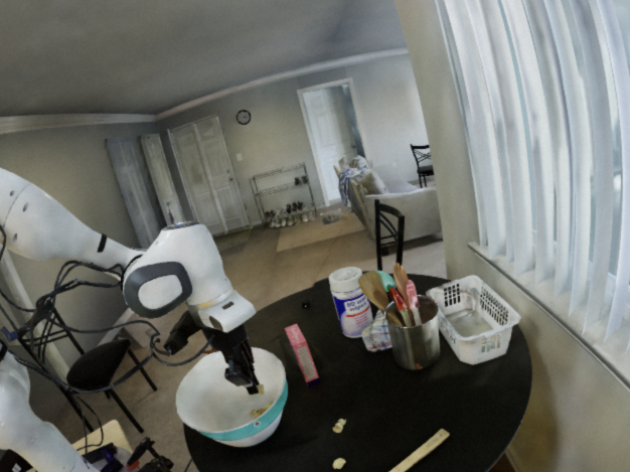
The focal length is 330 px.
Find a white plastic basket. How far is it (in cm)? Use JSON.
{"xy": [467, 341], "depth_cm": 73.9}
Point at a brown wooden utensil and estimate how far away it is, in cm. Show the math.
Position in the image: (377, 295)
Edge pixels: (367, 272), (379, 309)
Span in the image = sqrt((379 - 367)^2 + (309 - 272)^2) = 39 px
Real span: about 10.8 cm
Distance = focal length * real span / span in the image = 330 * 10.8 / 39 = 91.4 cm
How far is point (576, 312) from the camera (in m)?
0.636
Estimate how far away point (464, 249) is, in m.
1.283
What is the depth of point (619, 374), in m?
0.427
